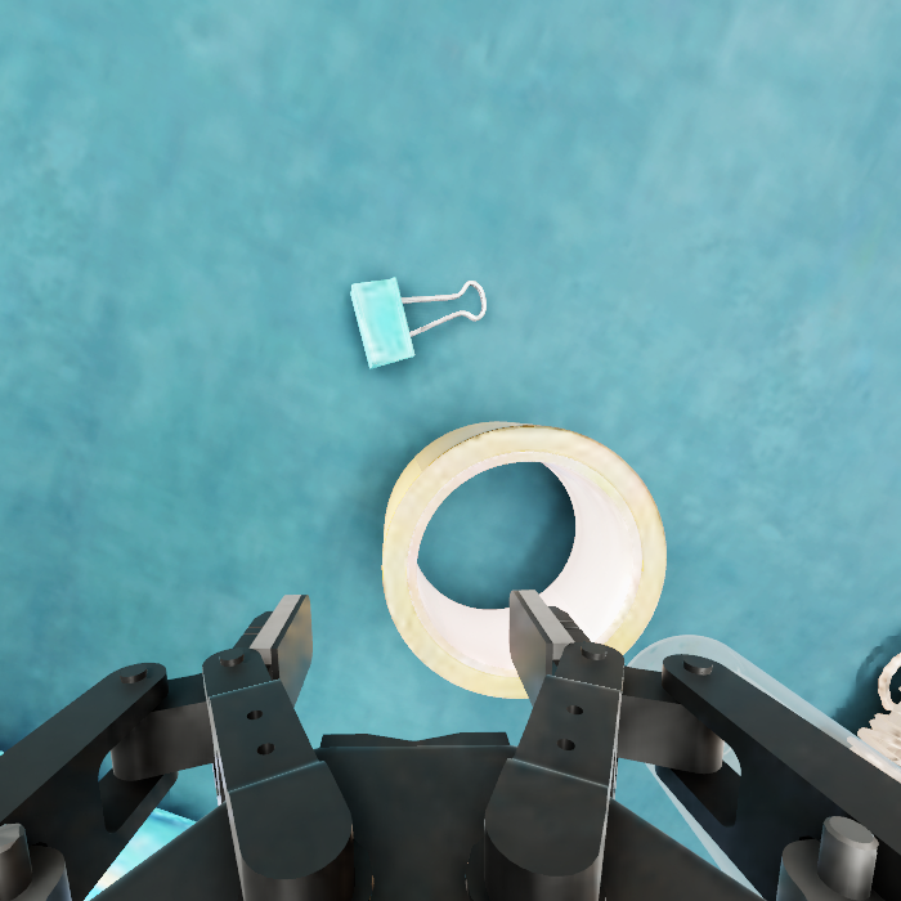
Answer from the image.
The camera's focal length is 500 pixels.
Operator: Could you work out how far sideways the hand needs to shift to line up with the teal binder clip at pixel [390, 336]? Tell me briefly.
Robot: 0.3 inches to the left.
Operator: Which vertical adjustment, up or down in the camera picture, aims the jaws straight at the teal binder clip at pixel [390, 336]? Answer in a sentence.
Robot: It has to go up to point at the teal binder clip at pixel [390, 336].
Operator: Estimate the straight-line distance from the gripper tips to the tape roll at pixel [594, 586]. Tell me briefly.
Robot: approx 3.6 inches
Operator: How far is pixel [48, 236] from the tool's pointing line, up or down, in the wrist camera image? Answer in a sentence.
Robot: That's 5.3 inches up, gripper frame.
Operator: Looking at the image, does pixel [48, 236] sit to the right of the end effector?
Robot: No.
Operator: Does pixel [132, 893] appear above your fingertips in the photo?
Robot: No.
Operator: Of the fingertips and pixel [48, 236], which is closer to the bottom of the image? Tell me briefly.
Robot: The fingertips are nearer the bottom of the image than pixel [48, 236].
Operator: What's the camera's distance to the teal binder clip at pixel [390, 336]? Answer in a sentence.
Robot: That's 8.1 inches.
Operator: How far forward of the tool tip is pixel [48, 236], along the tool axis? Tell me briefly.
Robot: 3.2 inches forward.
